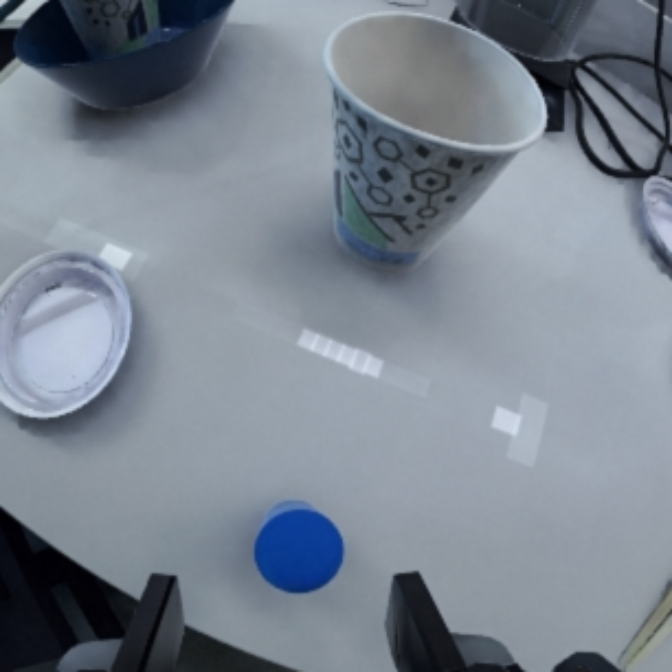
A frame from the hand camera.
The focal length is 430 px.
The paper cup near (464, 121) — depth? (in cm) Answer in a sentence.
Answer:
The depth is 18.6 cm.
Which sits closer to the camera, the point at (631, 473) or the power cord near (644, 172), in this frame? Answer in a sentence.
Answer:
The point at (631, 473) sits closer.
If I'm looking through this camera, how far away is the white lid near (53, 350)? (in cm) Tell me briefly.
Answer:
Approximately 19.2 cm.
Distance of the point at (56, 194) from the lens? (in cm) Answer in a sentence.
Answer:
That's 22.5 cm.
